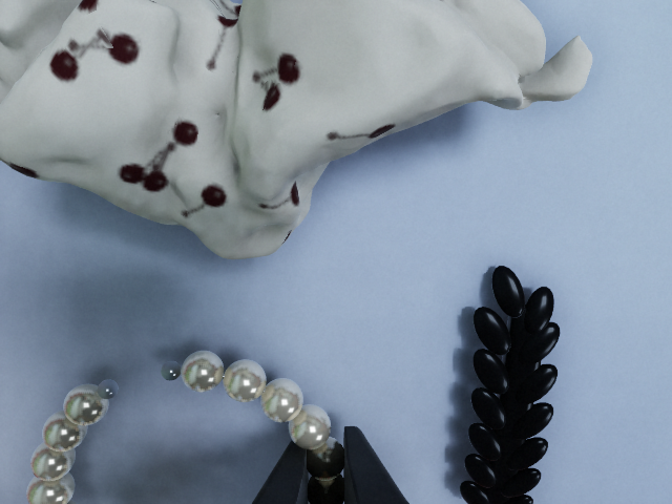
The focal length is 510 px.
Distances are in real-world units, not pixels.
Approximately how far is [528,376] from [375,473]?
0.04 m

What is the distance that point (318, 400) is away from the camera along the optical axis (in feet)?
0.39

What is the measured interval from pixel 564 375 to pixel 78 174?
0.352 feet

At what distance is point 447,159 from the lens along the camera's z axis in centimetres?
9.7

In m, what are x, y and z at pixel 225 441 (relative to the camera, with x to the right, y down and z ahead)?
(-0.027, 0.046, 0.122)

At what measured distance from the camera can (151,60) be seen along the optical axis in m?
0.06

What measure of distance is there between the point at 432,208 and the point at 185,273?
0.05 meters

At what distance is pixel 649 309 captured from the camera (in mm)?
110

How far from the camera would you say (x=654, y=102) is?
9.3 cm

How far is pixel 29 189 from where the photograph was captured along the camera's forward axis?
0.323ft

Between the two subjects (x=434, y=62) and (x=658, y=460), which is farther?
(x=658, y=460)

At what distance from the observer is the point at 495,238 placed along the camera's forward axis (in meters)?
0.10

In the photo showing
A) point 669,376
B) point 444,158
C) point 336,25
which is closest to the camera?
point 336,25

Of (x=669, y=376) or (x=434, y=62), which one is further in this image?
(x=669, y=376)

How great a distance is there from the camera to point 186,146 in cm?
6.9

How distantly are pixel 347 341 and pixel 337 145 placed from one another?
6.1 centimetres

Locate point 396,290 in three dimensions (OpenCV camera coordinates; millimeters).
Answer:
(13, 8, 107)
